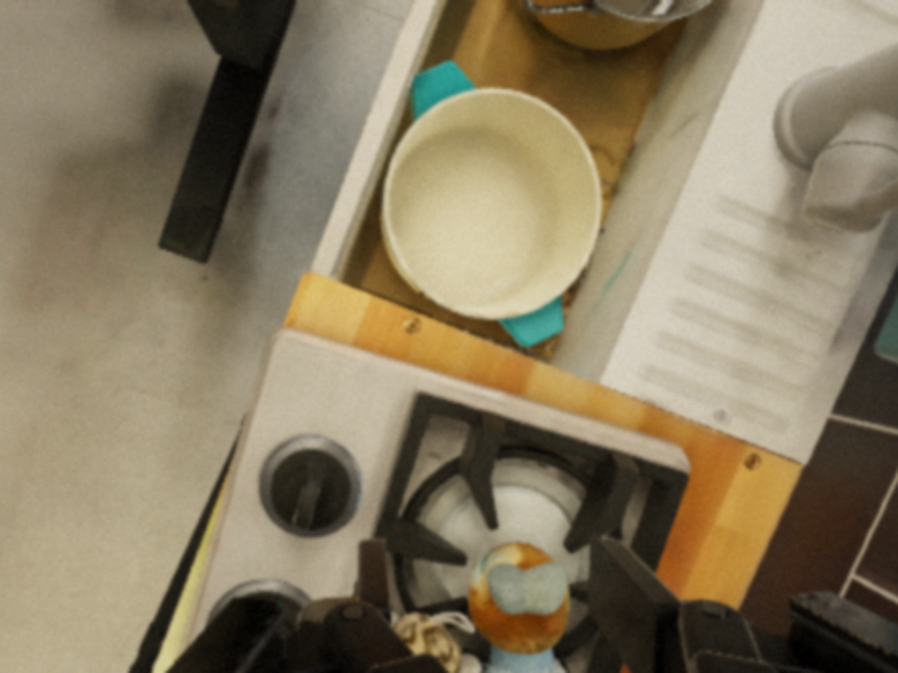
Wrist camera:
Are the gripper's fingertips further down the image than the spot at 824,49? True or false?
True.
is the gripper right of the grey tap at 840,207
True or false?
false
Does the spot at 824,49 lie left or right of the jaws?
The spot at 824,49? right.
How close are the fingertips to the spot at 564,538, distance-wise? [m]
About 0.151 m straight-line.
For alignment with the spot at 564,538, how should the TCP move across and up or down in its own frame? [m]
Go 0.066 m to the right and 0.047 m down.
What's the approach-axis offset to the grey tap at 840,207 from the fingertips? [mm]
Something like 95 mm.
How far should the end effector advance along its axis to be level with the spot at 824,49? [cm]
Estimated 15.5 cm.
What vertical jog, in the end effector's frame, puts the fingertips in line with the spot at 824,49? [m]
The up/down move of the end effector in its own frame that lines it up with the spot at 824,49 is 0.194 m up.
